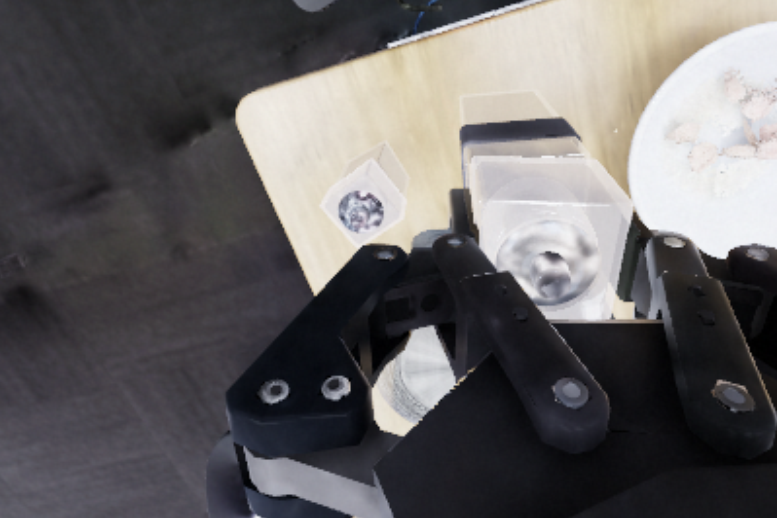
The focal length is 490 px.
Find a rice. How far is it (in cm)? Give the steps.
Position in the image: (721, 180)
Edge pixels: (714, 182), (763, 171)
Span in the image = sqrt((763 - 714)^2 + (182 - 171)^2) = 50 px
Physical span: about 3.4 cm
Depth = focal length * physical span / span in the image = 490 * 3.4 / 50 = 33.3 cm
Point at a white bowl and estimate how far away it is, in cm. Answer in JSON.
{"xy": [744, 219], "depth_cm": 34.9}
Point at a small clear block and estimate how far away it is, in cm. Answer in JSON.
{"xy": [376, 176], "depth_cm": 29.6}
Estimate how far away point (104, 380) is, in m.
1.488
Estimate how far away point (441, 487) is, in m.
0.069
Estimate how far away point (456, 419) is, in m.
0.080
